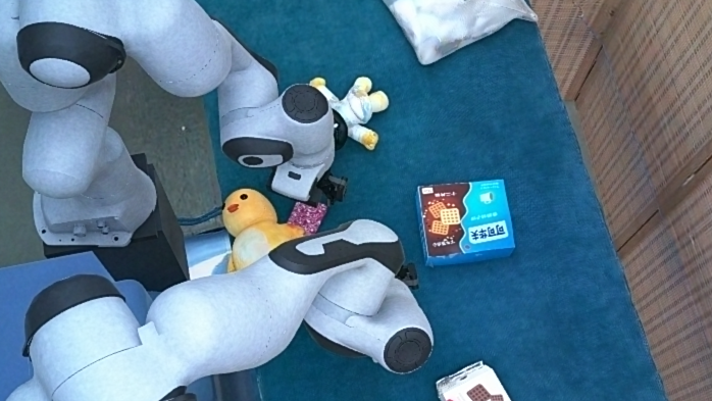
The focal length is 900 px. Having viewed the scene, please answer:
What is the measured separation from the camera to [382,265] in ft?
3.884

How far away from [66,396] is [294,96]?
2.042ft

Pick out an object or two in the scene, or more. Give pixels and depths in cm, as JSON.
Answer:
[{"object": "white plastic bag", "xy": [473, 13], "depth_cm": 185.0}, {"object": "cookie box", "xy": [487, 226], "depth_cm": 166.1}]

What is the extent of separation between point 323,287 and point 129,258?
724 millimetres

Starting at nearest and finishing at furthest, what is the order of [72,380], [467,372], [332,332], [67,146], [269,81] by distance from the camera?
[72,380], [332,332], [67,146], [269,81], [467,372]

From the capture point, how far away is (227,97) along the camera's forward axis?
4.615ft

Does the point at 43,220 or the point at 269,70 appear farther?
the point at 43,220

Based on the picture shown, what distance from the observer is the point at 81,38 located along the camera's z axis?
1.039 m

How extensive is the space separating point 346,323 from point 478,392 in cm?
45.7

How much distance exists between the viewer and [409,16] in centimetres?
185.4

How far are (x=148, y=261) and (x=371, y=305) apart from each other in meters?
0.776

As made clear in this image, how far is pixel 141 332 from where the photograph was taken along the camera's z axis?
36.21 inches

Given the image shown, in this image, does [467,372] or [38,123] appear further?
[467,372]

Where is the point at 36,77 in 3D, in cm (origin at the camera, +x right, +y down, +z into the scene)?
(-37.6, -14.5, 107.0)

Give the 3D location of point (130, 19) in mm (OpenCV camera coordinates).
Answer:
(-271, -217, 1091)

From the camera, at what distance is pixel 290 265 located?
3.412ft

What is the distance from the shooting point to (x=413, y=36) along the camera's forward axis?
6.048 feet

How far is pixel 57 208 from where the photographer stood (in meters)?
1.606
